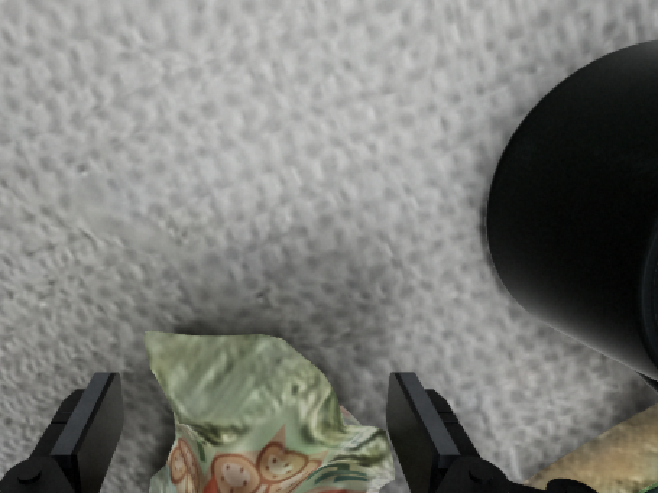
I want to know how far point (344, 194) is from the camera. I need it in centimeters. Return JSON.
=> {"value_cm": 15.5}
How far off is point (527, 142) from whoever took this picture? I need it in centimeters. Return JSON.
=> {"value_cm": 14.6}
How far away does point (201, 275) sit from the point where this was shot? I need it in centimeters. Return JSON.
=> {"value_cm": 15.6}
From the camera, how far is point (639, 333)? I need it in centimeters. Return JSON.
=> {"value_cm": 11.9}
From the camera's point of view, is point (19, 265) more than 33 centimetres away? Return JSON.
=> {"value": false}
